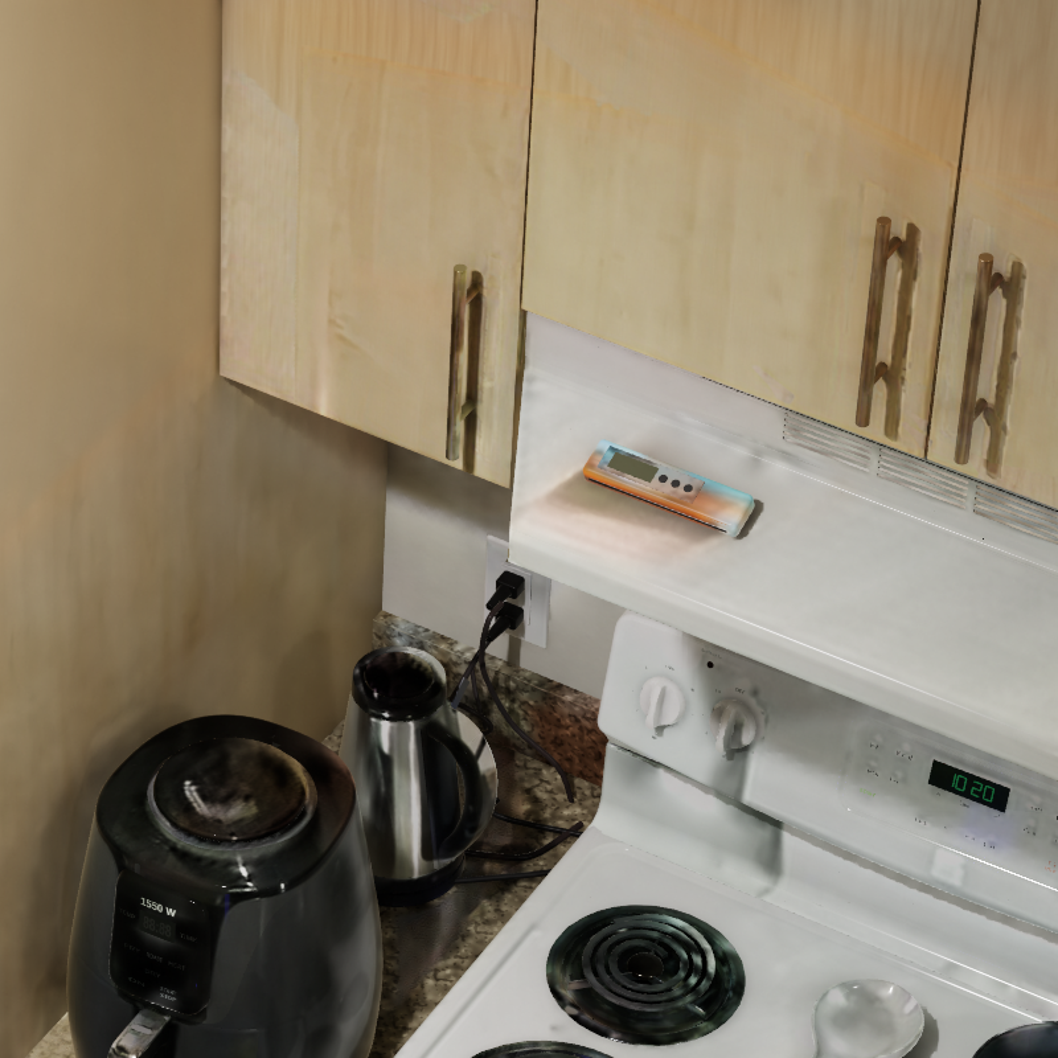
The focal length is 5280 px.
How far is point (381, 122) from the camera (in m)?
4.515
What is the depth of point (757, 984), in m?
4.996
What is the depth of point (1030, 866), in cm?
486.8
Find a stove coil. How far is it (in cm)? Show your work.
Position in the image: (640, 966)
Edge pixels: (584, 948), (713, 976)
Apparent span = √((713 − 584)² + (976 − 948)²) = 132 px
Physical span ≈ 12.5 cm
Distance from the camera = focal length × physical span / apparent span = 5280 × 12.5 / 132 = 500.0 cm
